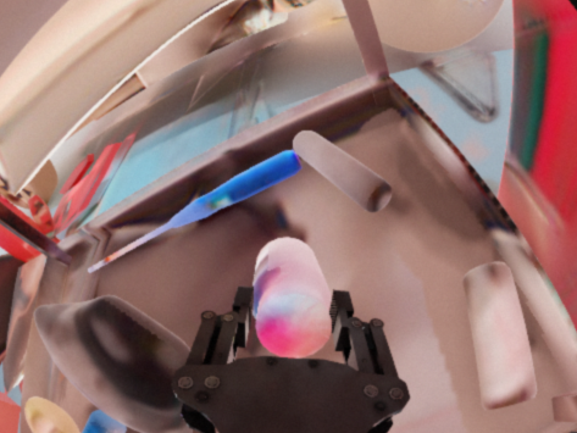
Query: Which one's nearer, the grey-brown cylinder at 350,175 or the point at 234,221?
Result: The grey-brown cylinder at 350,175, by the look of it.
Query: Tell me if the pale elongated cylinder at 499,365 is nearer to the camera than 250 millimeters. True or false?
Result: True.
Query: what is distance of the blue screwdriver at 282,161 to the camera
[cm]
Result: 34.8 centimeters or so.
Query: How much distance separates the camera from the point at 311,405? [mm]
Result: 98 millimeters or so.
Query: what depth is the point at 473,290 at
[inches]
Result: Depth: 7.3 inches.
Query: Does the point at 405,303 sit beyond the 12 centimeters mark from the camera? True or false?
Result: True.
